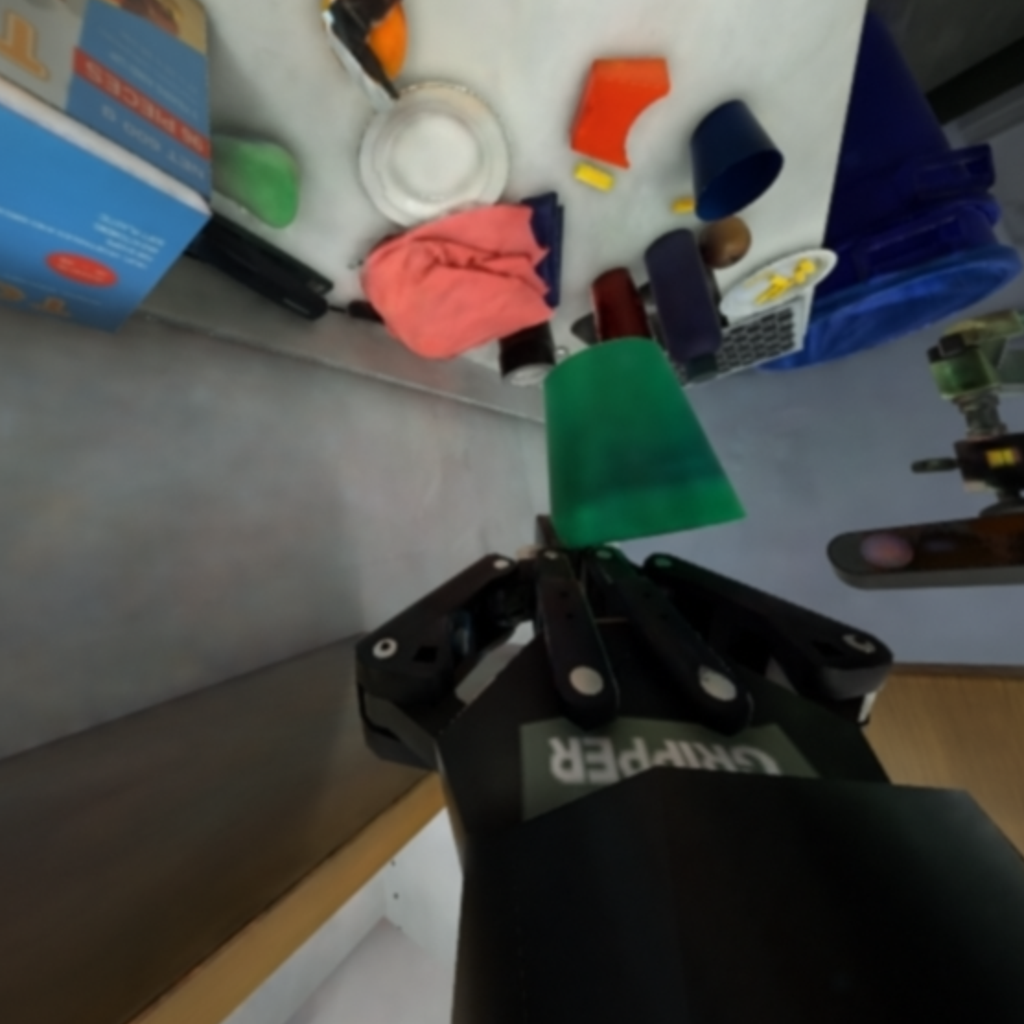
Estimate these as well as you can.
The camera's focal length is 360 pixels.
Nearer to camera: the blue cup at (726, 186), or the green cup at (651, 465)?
Looks like the green cup.
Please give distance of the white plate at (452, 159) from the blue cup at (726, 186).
Roughly 315 mm.
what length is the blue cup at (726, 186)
Around 101 mm, longest side.
